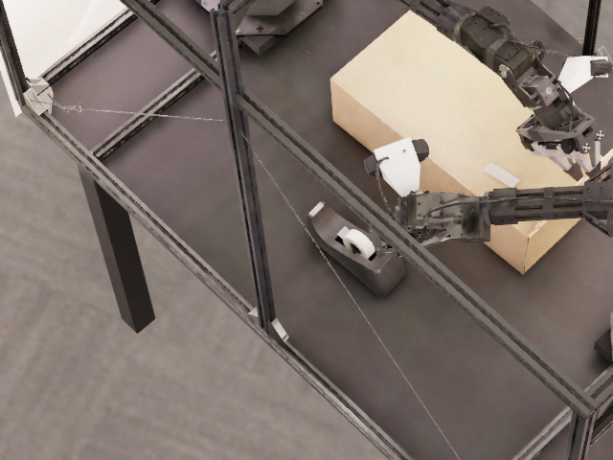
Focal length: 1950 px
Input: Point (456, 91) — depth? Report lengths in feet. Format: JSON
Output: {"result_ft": 10.1}
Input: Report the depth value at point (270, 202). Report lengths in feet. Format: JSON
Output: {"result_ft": 10.3}
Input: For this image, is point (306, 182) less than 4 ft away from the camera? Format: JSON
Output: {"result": false}
